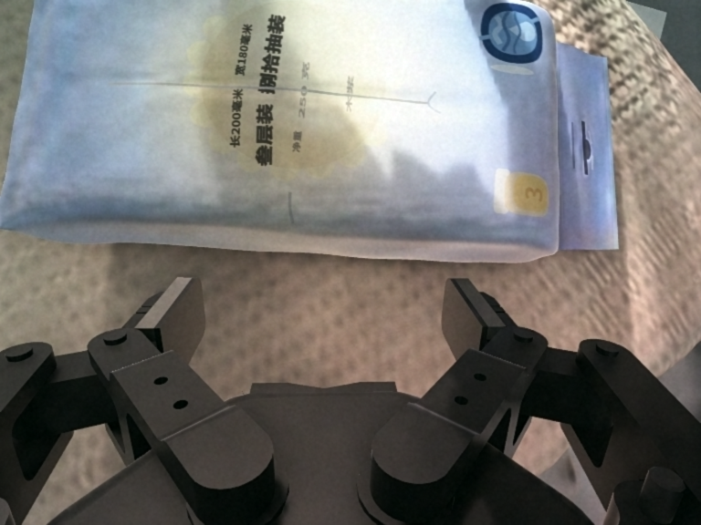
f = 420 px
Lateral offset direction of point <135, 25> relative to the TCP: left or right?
left
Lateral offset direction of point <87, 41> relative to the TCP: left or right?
left
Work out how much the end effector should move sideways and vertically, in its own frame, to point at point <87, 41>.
8.9cm left and 8.8cm up
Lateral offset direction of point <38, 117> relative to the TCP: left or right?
left
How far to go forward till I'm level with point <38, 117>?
roughly 3.2cm
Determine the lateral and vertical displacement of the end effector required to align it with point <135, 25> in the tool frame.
7.0cm left and 9.4cm up
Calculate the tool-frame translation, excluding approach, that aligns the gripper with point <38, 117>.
10.7cm left and 6.1cm up
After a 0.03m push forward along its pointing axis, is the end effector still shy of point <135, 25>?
yes
